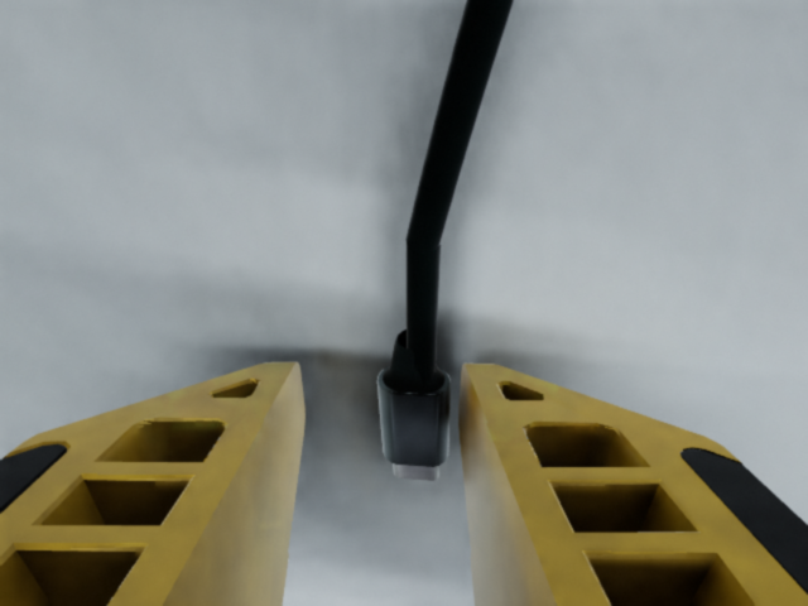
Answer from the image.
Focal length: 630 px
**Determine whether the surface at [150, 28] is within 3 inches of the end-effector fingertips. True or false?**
True

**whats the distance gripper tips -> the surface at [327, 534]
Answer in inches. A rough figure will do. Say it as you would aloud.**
Two inches

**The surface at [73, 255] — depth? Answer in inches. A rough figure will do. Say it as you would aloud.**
Four inches

